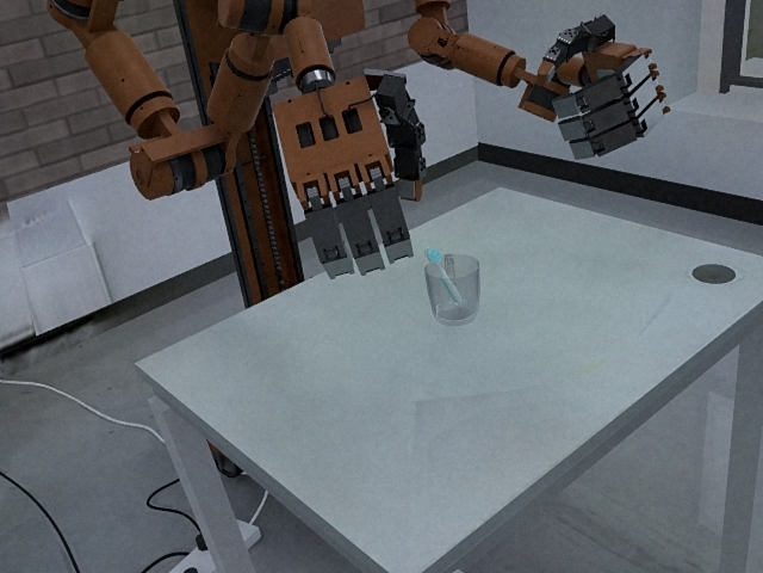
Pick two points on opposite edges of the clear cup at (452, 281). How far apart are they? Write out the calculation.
True span: about 10.8 cm
Edges: (450, 254), (456, 325)
Span in the image = sqrt((456 - 450)^2 + (325 - 254)^2) = 71 px
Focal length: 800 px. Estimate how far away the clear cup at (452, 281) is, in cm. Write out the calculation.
Distance from the camera = focal length * true span / span in the image = 800 * 10.8 / 71 = 121.7 cm
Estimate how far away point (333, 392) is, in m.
1.071
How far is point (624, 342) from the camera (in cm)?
108.8
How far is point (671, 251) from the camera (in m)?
1.298
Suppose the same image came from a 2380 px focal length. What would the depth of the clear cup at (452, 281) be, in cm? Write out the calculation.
Distance from the camera = focal length * true span / span in the image = 2380 * 10.8 / 71 = 362.0 cm
